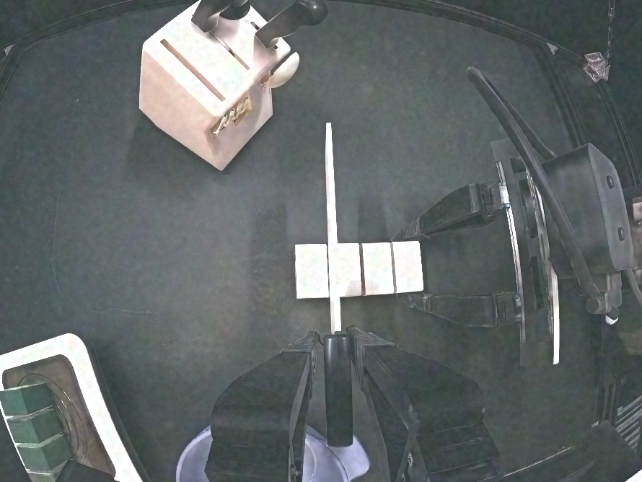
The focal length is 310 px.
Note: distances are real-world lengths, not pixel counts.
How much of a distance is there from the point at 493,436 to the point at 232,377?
25.7 cm

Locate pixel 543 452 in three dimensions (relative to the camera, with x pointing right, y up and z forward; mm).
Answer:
(253, -243, 231)

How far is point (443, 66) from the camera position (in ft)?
1.027

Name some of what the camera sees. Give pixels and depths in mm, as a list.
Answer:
- white block (317, 262): 212 mm
- black handled knife (340, 346): 125 mm

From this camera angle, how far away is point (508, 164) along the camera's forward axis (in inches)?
6.85

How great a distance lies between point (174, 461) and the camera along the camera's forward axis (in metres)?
0.200

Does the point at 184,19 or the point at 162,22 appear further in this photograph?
the point at 162,22

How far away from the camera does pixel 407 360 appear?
0.310ft

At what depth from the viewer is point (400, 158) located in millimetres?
278

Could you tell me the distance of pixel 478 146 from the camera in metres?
0.293

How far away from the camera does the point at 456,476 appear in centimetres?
5.1

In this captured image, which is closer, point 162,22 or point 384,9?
point 162,22

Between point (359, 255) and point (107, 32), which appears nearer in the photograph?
point (359, 255)

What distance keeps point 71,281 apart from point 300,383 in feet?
0.864

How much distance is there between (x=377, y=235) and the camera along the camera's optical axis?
260 mm

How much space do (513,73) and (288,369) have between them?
459 millimetres

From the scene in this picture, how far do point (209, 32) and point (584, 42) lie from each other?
61.3 cm

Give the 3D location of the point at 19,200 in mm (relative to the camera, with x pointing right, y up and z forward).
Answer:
(-337, 44, 227)
